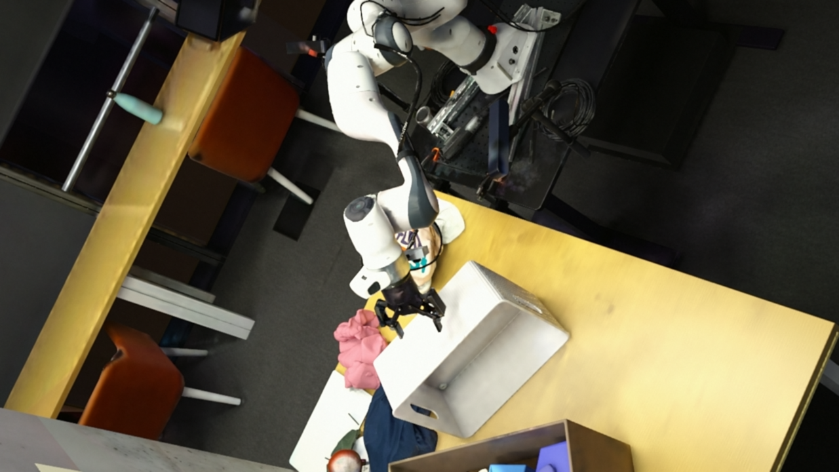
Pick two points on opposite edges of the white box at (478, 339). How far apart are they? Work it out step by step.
Actual span ≈ 42.7 cm
Edges: (400, 418), (527, 291)
Span in the image = sqrt((527 - 400)^2 + (418 - 291)^2) = 180 px
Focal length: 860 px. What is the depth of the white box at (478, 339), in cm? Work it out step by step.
Depth = focal length * actual span / span in the image = 860 * 42.7 / 180 = 204.0 cm
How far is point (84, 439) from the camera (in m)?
1.963
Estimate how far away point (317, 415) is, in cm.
253.3
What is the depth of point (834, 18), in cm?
271.9
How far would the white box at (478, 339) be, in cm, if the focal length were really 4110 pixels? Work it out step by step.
Depth = focal length * actual span / span in the image = 4110 * 42.7 / 180 = 975.0 cm
